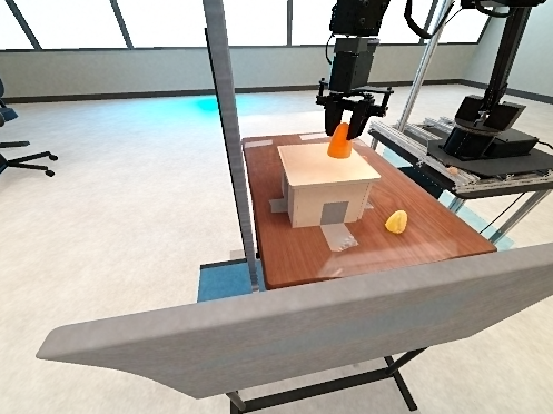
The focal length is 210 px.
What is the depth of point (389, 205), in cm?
42.5
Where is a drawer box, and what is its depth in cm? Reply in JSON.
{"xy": [347, 185], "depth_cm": 33.0}
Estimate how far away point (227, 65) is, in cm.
11.1
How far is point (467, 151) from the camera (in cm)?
50.9
